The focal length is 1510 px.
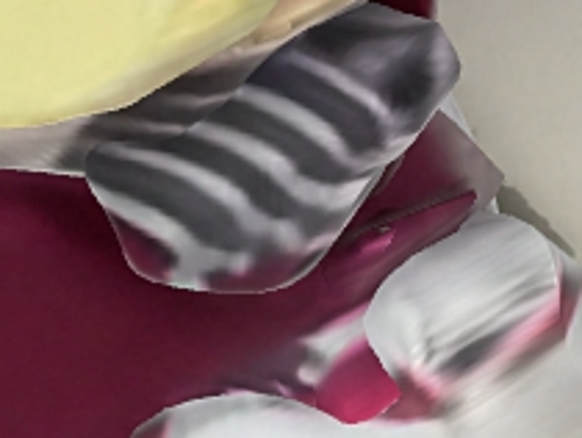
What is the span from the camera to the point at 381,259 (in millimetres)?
215

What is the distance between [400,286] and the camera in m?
0.22

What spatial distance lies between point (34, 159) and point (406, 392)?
2.60 inches

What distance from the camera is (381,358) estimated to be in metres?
0.22

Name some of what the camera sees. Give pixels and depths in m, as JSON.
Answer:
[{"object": "striped sock", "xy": [223, 212], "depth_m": 0.195}]

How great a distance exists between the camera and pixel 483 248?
0.23m

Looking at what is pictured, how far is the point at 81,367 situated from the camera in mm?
213

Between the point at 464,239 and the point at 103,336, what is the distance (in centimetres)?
5.9

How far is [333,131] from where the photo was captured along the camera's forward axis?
18.8 centimetres

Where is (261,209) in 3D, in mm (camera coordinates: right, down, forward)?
(-4, -1, 195)

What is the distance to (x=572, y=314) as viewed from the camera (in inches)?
9.99

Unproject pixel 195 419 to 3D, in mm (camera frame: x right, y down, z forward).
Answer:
(-13, 29, 220)

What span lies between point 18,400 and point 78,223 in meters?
0.03

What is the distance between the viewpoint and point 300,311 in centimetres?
21.3
